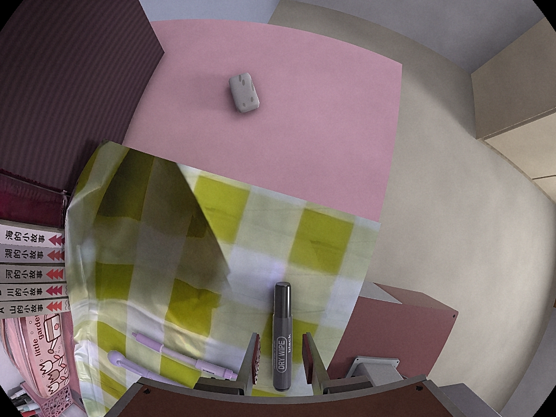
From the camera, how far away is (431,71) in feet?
3.054

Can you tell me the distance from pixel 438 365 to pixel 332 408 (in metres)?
1.492

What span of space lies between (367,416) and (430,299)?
908mm

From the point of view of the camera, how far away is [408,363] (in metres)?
0.575

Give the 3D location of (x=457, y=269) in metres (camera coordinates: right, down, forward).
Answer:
(0.936, 0.319, 0.895)

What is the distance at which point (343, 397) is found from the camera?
7.7 centimetres

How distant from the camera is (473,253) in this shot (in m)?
0.896

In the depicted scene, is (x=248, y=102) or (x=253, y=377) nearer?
(x=253, y=377)

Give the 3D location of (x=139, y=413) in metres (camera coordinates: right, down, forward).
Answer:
(-0.059, 0.087, 0.055)

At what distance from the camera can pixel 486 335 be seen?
874mm

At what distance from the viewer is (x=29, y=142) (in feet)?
0.302

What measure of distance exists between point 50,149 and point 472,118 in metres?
1.638

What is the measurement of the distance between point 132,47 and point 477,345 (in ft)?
6.359

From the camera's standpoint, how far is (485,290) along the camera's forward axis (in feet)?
2.909

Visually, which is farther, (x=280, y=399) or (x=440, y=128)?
(x=440, y=128)

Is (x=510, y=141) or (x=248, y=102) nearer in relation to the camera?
(x=248, y=102)

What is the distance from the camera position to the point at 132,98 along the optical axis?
0.201m
